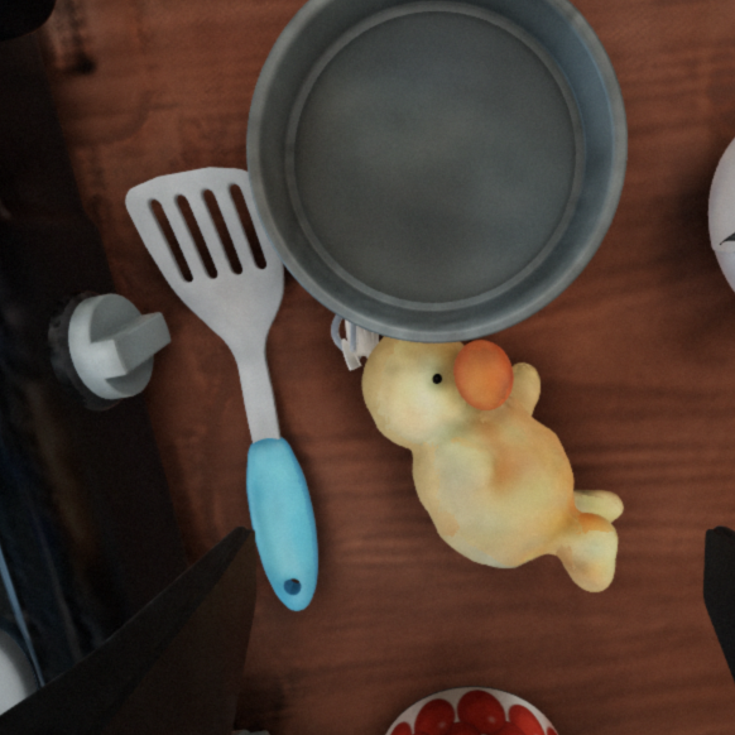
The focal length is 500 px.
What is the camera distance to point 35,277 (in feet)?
0.396

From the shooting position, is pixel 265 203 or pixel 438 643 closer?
pixel 265 203

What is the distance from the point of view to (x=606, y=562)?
11.8 centimetres

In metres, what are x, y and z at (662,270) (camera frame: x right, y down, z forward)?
(0.085, -0.028, 0.137)

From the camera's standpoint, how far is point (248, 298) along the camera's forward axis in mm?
146

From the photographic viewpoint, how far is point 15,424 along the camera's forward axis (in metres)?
0.117

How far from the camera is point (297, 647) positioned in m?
0.175

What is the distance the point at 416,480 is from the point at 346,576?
56 mm

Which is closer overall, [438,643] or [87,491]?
[87,491]

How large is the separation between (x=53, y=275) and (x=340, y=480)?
0.095 meters

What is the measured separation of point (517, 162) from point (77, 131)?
0.404 feet

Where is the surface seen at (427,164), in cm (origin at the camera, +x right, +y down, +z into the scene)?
(1.1, -3.8, 9.0)

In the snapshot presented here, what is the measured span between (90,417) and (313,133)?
0.299 feet

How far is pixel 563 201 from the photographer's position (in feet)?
0.295

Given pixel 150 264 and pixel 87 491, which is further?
pixel 150 264

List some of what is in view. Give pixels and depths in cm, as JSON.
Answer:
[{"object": "spatula", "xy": [280, 499], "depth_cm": 15.3}, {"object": "yellow duck doll", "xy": [479, 413], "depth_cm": 12.4}, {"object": "pineapple can", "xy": [451, 177], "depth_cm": 9.1}]

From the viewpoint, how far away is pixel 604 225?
8.4 centimetres

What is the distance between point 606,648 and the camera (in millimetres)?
167
